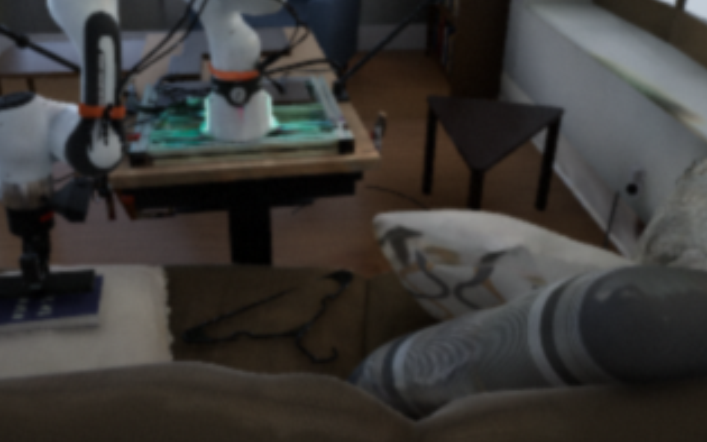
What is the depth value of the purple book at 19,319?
I'd estimate 1.089 meters.
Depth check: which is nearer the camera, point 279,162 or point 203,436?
It's point 203,436.
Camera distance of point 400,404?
1.104 meters.
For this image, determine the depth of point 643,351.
I'd estimate 0.700 meters.
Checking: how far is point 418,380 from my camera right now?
It's 1.048 meters away.
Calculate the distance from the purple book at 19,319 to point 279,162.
It comes to 0.626 meters.
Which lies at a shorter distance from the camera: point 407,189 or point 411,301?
That would be point 411,301.
